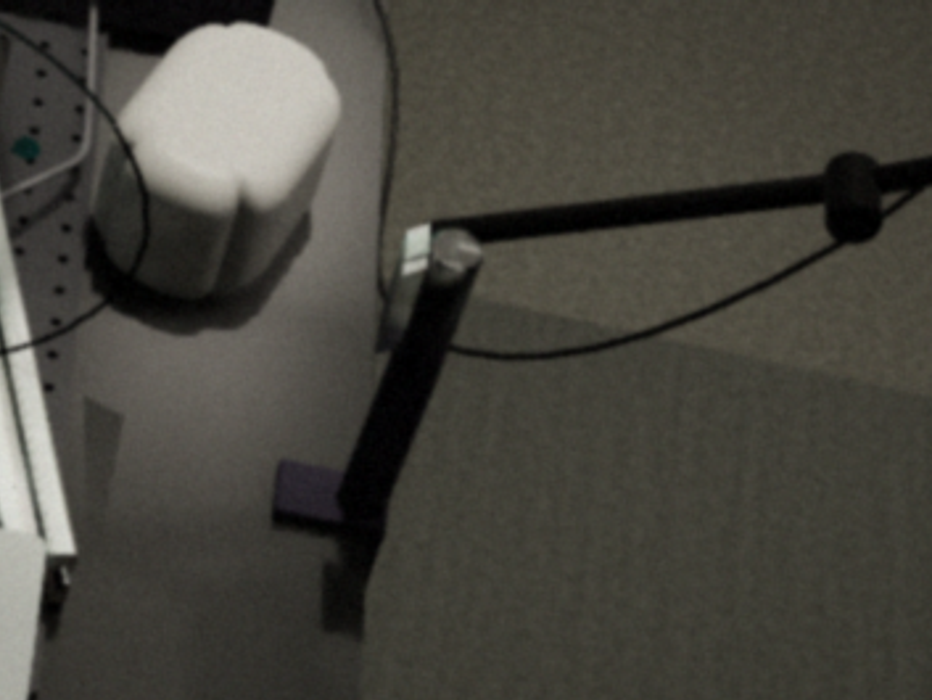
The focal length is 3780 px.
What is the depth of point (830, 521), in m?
3.185
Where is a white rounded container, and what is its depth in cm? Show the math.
Position in the image: (257, 122)
Opposite edges: (130, 100), (300, 218)
Span in the image = sqrt((300 - 130)^2 + (218 - 100)^2) = 207 px
Real span ≈ 12.4 cm
Depth = focal length * real span / span in the image = 3780 * 12.4 / 207 = 226.4 cm
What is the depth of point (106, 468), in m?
2.068
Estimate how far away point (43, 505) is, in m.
1.974
